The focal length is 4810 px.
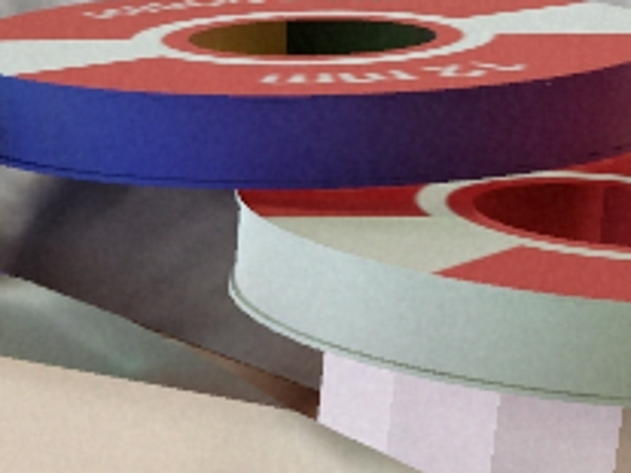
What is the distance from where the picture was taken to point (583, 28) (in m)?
0.637

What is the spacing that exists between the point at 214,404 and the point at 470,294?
0.106 feet

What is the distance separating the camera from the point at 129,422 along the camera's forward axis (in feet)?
1.830

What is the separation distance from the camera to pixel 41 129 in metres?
0.604

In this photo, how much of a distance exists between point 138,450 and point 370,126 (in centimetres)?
5.8

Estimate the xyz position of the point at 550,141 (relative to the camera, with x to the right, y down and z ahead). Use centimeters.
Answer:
(2.9, -1.2, 60.0)

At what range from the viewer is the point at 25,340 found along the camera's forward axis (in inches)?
23.12

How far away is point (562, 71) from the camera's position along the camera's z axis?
60.2cm

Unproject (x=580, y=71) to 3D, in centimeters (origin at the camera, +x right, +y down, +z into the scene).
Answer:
(3.3, -2.1, 60.1)

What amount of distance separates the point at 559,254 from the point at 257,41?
8.6 centimetres

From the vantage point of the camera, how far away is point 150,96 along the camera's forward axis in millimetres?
592

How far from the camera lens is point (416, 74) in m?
0.601

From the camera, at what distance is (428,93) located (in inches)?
23.21
